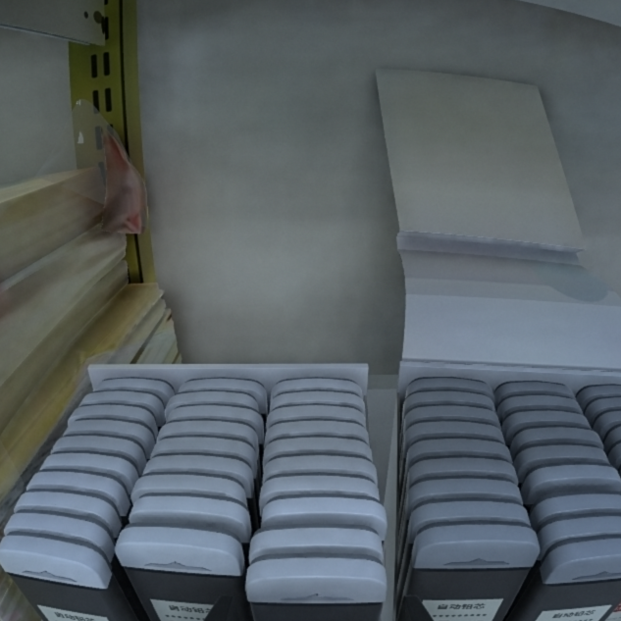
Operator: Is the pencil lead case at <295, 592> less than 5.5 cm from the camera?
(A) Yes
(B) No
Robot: (B)
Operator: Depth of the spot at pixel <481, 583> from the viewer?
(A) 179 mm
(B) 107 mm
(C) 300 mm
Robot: (B)
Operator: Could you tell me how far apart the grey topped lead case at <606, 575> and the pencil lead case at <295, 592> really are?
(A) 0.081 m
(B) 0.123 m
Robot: (A)
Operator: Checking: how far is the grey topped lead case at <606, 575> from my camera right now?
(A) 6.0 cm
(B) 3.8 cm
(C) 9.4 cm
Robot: (C)
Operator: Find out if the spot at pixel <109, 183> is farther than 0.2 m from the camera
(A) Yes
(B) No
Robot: (A)
